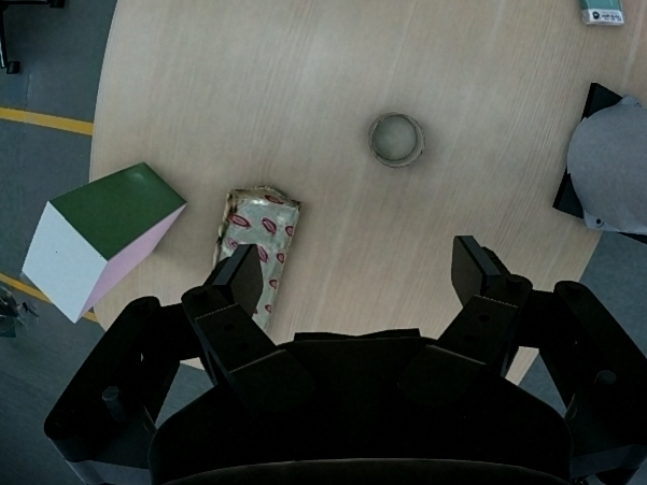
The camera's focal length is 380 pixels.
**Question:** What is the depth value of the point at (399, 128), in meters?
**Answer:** 0.396 meters or so.

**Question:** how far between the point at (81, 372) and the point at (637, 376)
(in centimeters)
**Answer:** 13.0 centimeters or so.

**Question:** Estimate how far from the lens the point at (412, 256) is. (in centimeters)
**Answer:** Looks like 45.4 centimeters.

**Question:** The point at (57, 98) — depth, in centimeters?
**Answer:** 107.4 centimeters.

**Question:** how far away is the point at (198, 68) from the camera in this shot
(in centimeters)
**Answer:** Its depth is about 38.9 centimeters.

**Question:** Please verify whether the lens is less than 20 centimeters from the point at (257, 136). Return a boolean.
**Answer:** false

